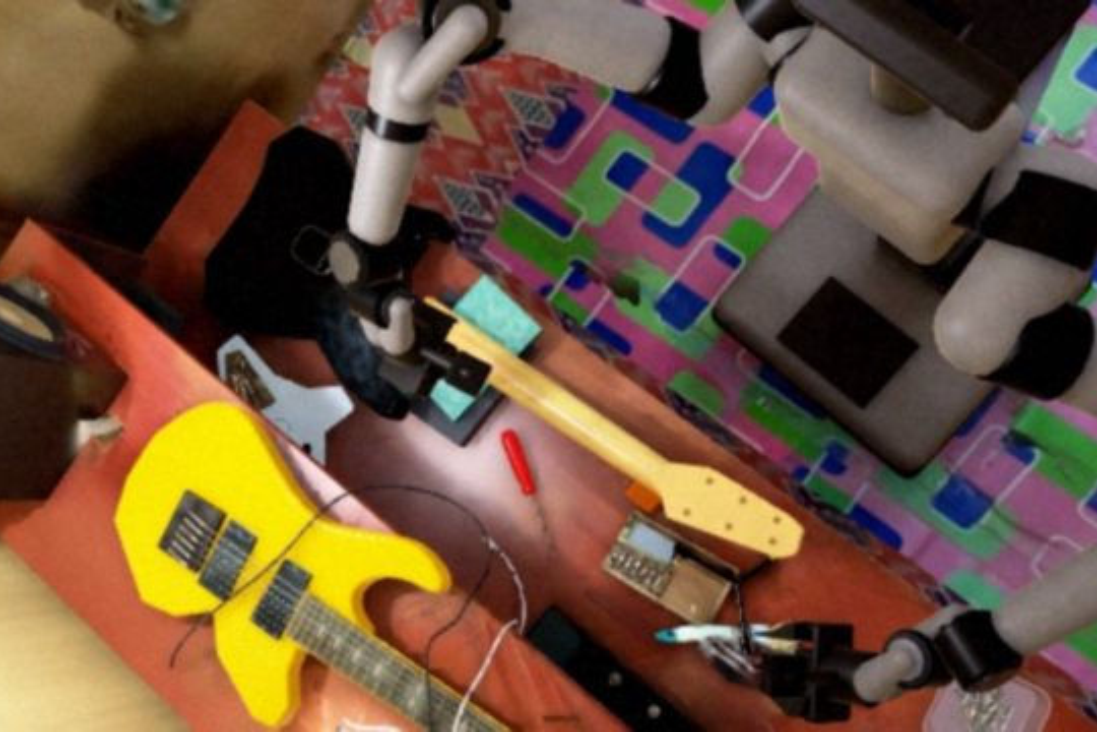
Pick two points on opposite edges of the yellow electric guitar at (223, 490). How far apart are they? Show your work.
Real size ≈ 23.4 cm
Endpoints: (130, 563), (277, 449)
Apparent size = √((277 - 130)² + (563 - 449)²) = 186 px
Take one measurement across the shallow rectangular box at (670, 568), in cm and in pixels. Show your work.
Real size ≈ 9.3 cm
Endpoints: (652, 601), (687, 538)
Apparent size = √((687 - 652)² + (601 - 538)²) = 72 px
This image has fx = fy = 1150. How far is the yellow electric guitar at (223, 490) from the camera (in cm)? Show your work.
Distance from the camera = focal length · real size / apparent size = 1150 · 23.4 / 186 = 144.7 cm
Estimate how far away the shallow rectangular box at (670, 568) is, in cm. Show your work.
Distance from the camera = focal length · real size / apparent size = 1150 · 9.3 / 72 = 148.5 cm
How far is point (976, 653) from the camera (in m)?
1.070
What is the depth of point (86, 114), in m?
2.168
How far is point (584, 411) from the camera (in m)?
1.464
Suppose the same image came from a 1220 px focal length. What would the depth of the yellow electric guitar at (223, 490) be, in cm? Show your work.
Distance from the camera = focal length · real size / apparent size = 1220 · 23.4 / 186 = 153.5 cm
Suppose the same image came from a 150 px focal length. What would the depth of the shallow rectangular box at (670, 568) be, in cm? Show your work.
Distance from the camera = focal length · real size / apparent size = 150 · 9.3 / 72 = 19.4 cm
